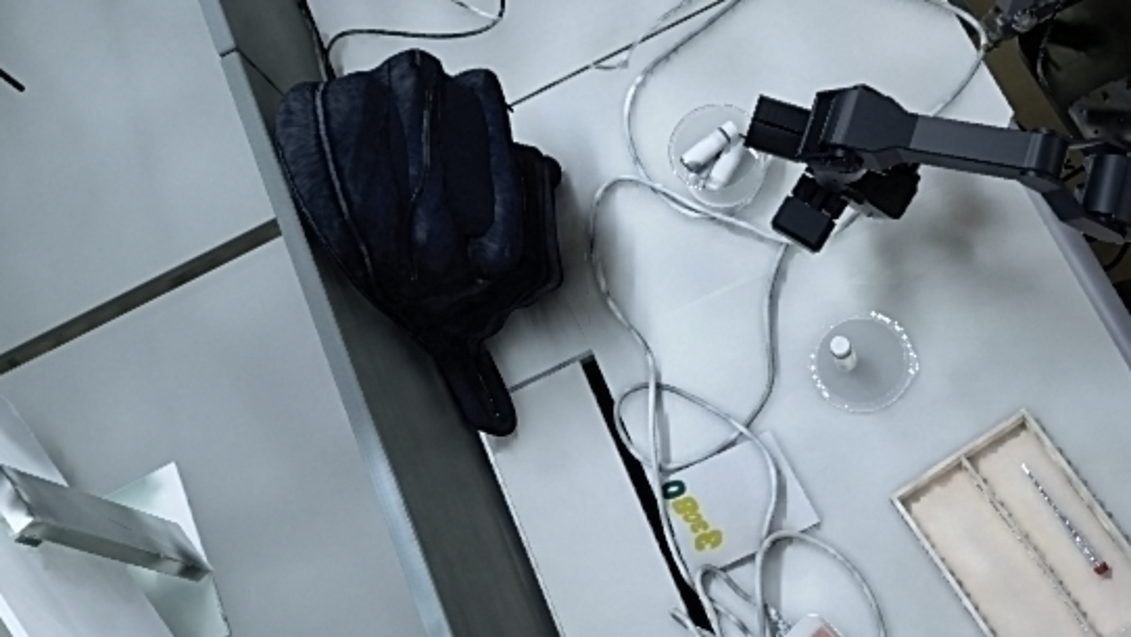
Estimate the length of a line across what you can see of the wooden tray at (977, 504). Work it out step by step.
Real size ≈ 18.2 cm
Edges: (968, 612), (1107, 516)
Size in the image = √((1107 − 968)² + (612 − 516)²) = 169 px
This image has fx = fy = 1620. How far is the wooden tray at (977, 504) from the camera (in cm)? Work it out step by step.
Distance from the camera = focal length × real size / size in the image = 1620 × 18.2 / 169 = 174.5 cm
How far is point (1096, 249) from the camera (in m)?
2.594
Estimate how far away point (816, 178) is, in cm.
174.5
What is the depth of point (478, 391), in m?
1.963
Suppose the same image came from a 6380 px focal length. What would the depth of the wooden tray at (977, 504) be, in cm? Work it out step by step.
Distance from the camera = focal length × real size / size in the image = 6380 × 18.2 / 169 = 687.1 cm
